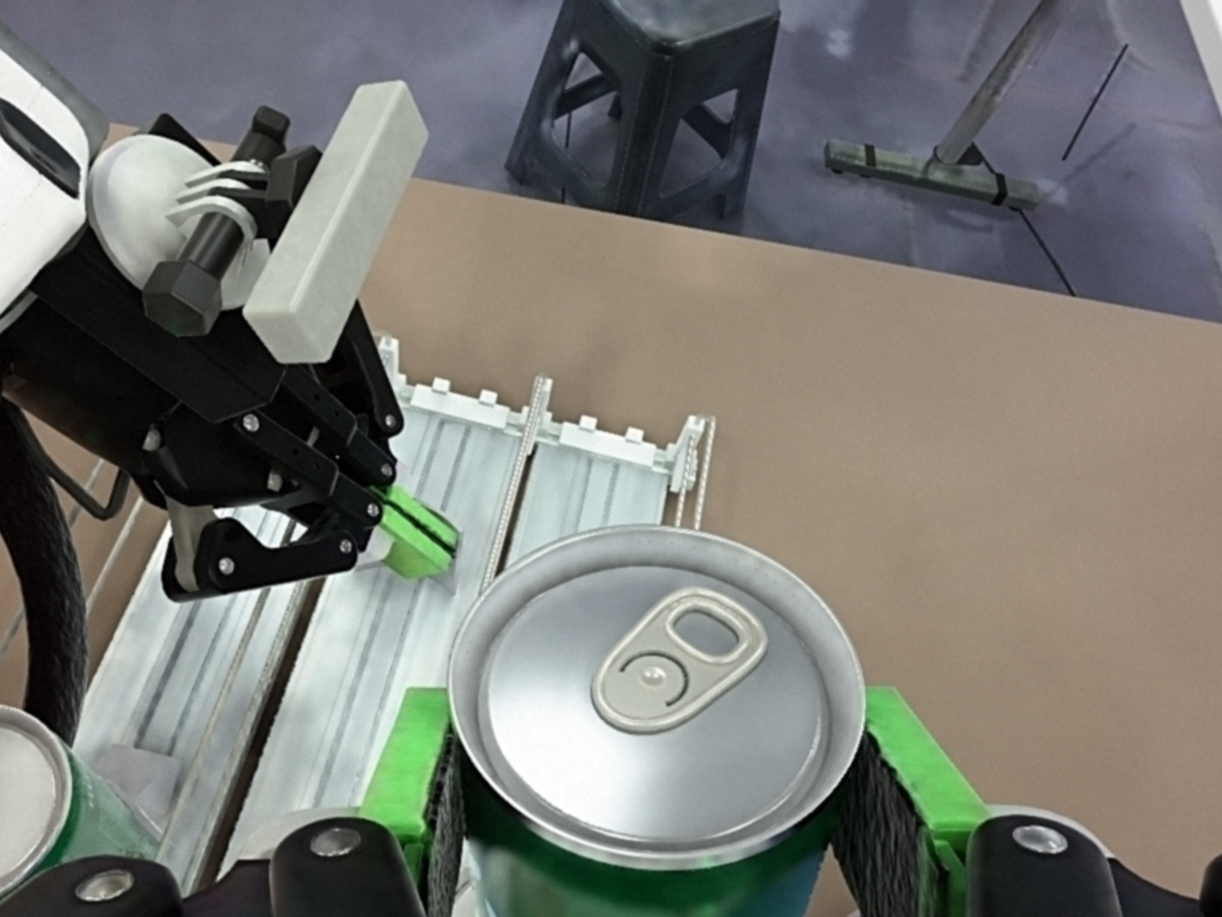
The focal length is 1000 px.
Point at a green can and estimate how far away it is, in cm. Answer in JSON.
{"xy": [650, 675], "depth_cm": 12.8}
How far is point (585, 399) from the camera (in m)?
0.519
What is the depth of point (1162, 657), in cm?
49.5
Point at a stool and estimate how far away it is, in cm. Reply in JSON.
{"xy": [676, 57], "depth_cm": 142.0}
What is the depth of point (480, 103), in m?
1.945
